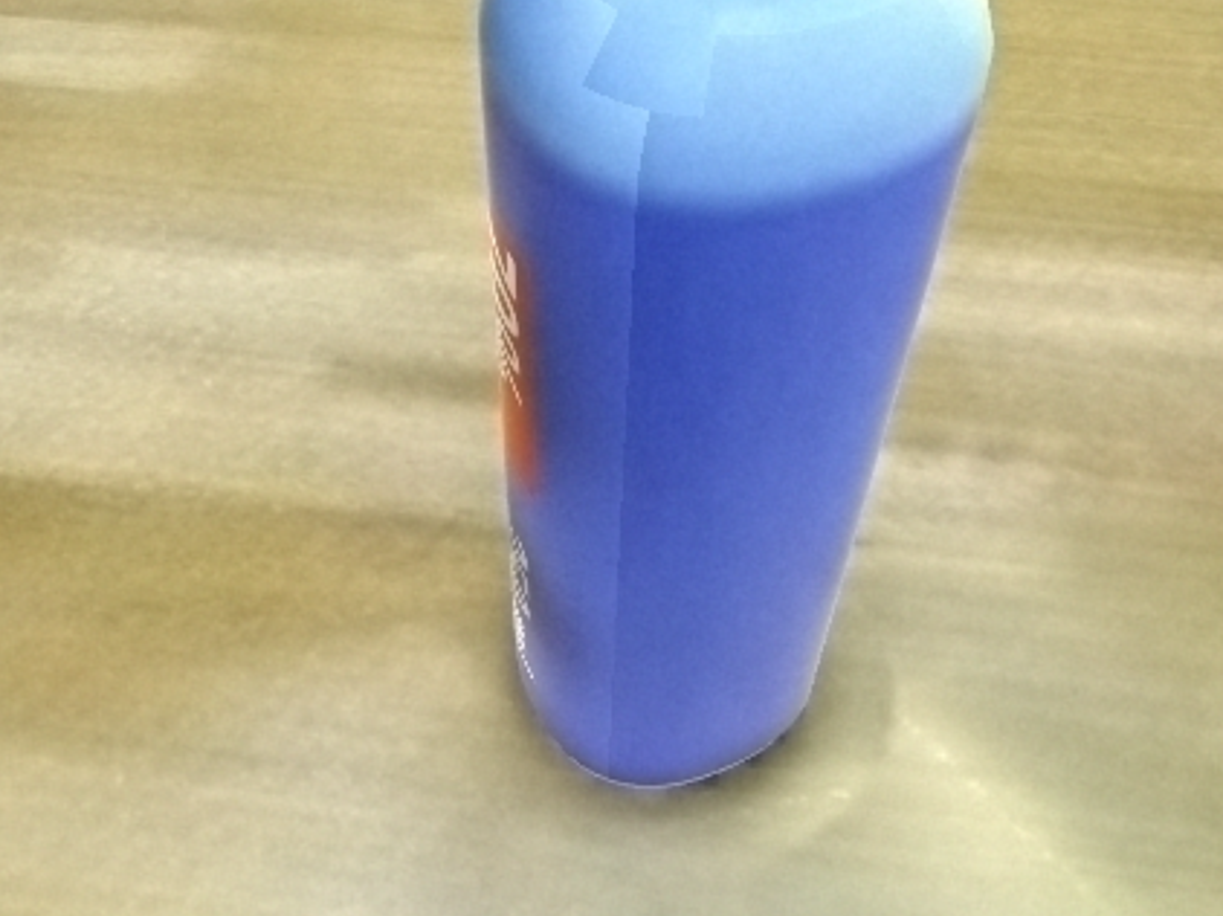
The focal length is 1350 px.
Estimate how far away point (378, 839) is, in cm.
21.3
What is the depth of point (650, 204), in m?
0.120
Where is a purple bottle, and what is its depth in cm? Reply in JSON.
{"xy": [694, 323], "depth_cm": 13.1}
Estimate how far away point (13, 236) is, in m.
0.300
